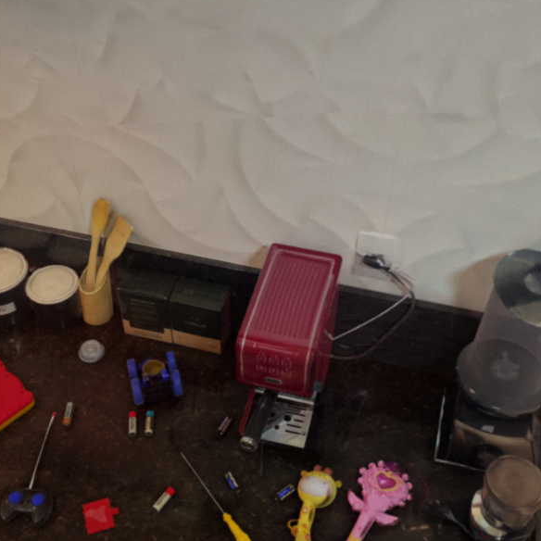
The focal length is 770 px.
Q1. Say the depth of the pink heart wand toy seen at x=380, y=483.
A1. 1.40m.

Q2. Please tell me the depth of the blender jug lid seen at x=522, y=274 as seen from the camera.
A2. 1.26m.

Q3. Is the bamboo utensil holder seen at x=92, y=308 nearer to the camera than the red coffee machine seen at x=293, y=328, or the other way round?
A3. The red coffee machine.

